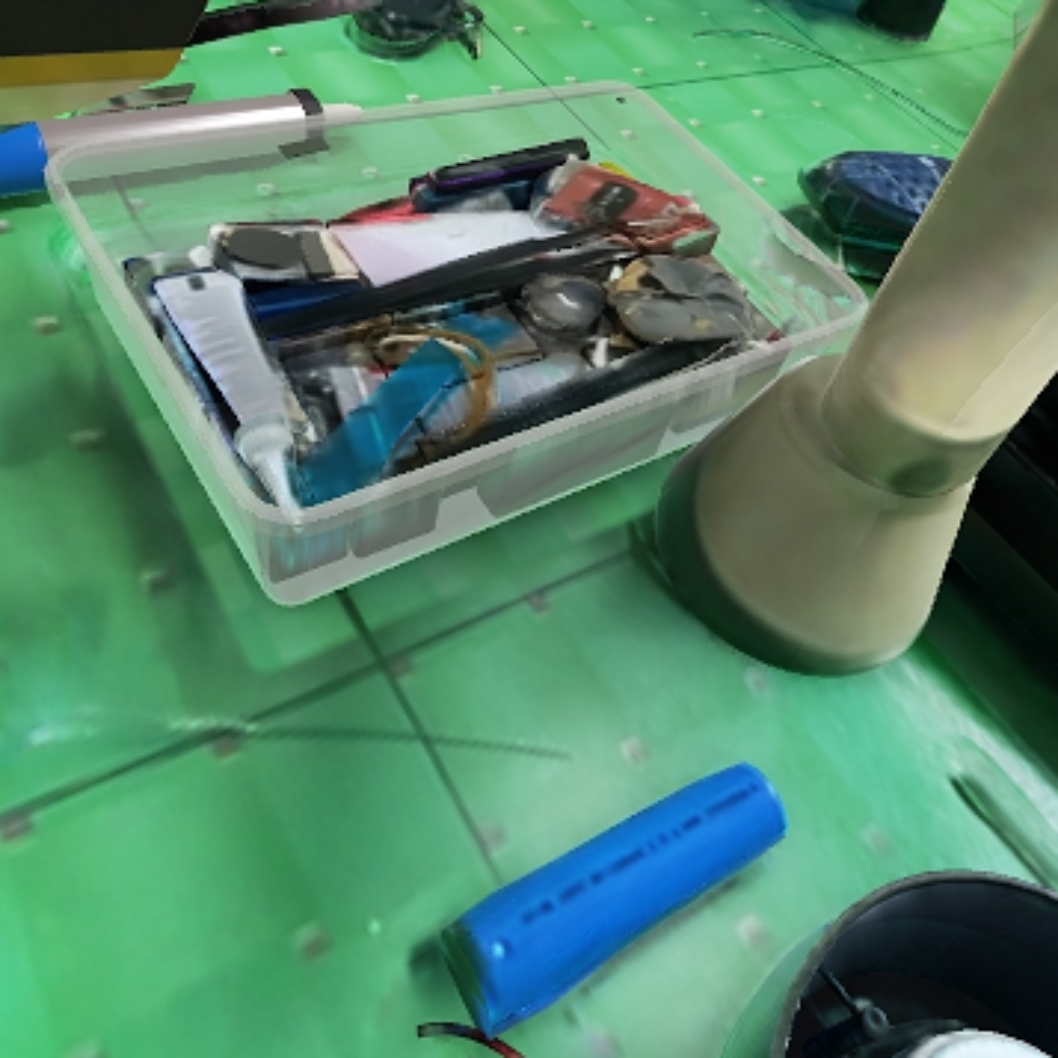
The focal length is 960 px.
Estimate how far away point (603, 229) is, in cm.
31.2
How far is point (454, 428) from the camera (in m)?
0.23
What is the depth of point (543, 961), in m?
0.18
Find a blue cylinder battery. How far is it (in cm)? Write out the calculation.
Location: (558, 935)
Edges: (459, 989), (770, 782)
Span in the image = sqrt((770 - 459)^2 + (989 - 782)^2) = 374 px
Physical span: about 7.7 cm
Distance from the camera = focal length * physical span / span in the image = 960 * 7.7 / 374 = 19.8 cm
